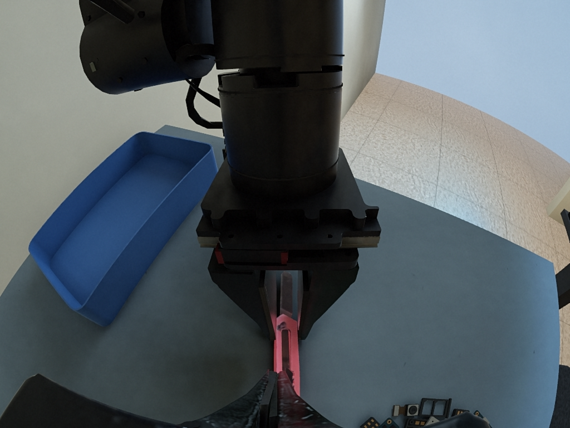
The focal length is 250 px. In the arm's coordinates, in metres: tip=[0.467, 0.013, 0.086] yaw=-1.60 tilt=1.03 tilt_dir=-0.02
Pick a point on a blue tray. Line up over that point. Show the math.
Blue tray: pixel (162, 175)
Spot straight below the gripper: (277, 373)
Offset right in the picture ≈ -0.140 m
Offset up in the picture ≈ 0.195 m
Picture right, in the arm's axes = (cos(yaw), sin(yaw)) = (cos(-1.60), sin(-1.60)) = (-0.029, -1.000)
Picture up, in the arm's axes = (-sin(yaw), cos(yaw)) = (1.000, -0.029)
Move = offset right * picture right + offset up * picture up = -0.140 * (-0.029, -1.000) + 0.195 * (1.000, -0.029) = (0.199, 0.134) m
New position = tip + move = (0.467, 0.013) + (0.199, 0.134) = (0.666, 0.147) m
Length of the move = sqrt(0.199^2 + 0.134^2) = 0.240 m
Lined up before the move (within 0.02 m)? 0.240 >= 0.02, so no
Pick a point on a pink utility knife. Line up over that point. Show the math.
Pink utility knife: pixel (283, 361)
Spot straight below the gripper: (277, 373)
Offset right in the picture ≈ 0.003 m
Offset up in the picture ≈ 0.008 m
Picture right, in the arm's axes = (cos(yaw), sin(yaw)) = (cos(-1.60), sin(-1.60)) = (-0.029, -1.000)
Picture up, in the arm's axes = (-sin(yaw), cos(yaw)) = (1.000, -0.029)
Move = offset right * picture right + offset up * picture up = 0.003 * (-0.029, -1.000) + 0.008 * (1.000, -0.029) = (0.008, -0.003) m
New position = tip + move = (0.467, 0.013) + (0.008, -0.003) = (0.475, 0.010) m
Length of the move = sqrt(0.008^2 + (-0.003)^2) = 0.009 m
Lined up before the move (within 0.02 m)? 0.009 < 0.02, so yes
